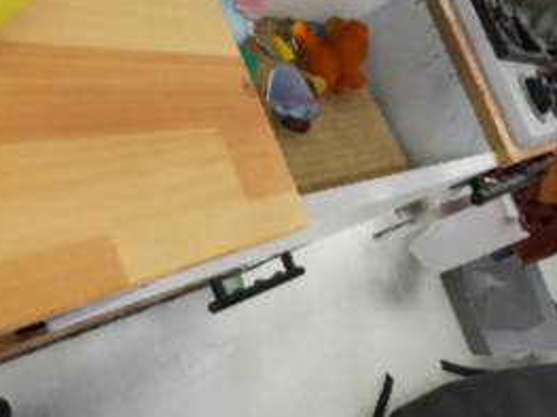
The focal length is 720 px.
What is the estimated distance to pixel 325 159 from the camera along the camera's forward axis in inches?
20.32

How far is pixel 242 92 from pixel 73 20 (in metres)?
0.082

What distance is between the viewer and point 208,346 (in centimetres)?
106.3

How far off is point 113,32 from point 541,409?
5.767 ft

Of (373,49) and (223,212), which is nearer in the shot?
(223,212)

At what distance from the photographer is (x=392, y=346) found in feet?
4.836

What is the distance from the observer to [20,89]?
201 mm

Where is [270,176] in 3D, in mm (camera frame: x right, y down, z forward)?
(-3, -13, 283)

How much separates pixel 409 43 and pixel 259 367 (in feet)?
2.208

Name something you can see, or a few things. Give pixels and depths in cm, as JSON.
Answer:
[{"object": "orange plush toy", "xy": [337, 49], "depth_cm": 54.0}]

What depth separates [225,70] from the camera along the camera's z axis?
28.7 cm

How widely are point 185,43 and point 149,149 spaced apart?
0.191 feet

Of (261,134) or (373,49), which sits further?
(373,49)

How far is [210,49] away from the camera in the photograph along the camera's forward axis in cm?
28.4

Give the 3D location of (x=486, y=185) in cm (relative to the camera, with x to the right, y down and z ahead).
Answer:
(19.4, -2.2, 67.2)

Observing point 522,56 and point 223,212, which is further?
point 522,56

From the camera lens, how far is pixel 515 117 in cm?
58.4

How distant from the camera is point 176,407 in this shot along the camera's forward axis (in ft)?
3.196
